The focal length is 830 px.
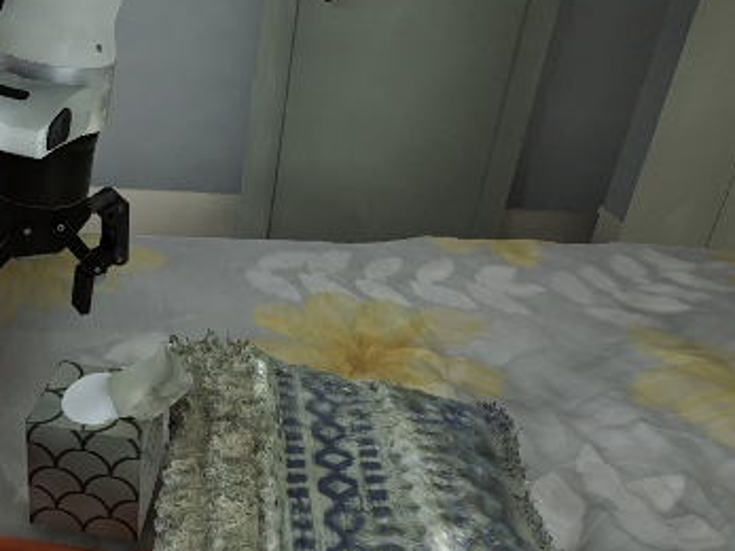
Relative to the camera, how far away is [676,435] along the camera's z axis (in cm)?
119.5

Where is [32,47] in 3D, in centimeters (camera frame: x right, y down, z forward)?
(-20.7, -14.1, 50.1)

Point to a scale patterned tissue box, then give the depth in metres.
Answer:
[73,446], 0.769 metres

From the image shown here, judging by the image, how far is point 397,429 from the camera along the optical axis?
856 mm

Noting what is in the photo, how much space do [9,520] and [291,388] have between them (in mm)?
324

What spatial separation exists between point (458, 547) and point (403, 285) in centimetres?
81.3

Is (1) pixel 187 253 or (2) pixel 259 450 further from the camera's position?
(1) pixel 187 253

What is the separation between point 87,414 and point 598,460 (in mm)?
672

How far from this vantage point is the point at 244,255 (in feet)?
4.991

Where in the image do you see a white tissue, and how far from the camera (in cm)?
(126,386), 81.0 cm

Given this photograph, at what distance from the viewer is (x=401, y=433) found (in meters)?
0.853

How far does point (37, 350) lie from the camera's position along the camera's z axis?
112.1cm

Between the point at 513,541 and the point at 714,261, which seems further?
the point at 714,261

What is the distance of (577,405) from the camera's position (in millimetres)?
1258

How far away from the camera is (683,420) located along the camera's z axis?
1.245 m

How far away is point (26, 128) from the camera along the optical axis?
18.86 inches

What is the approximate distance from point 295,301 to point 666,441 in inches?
23.58

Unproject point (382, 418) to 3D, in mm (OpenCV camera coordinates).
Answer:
(15, 150, 873)
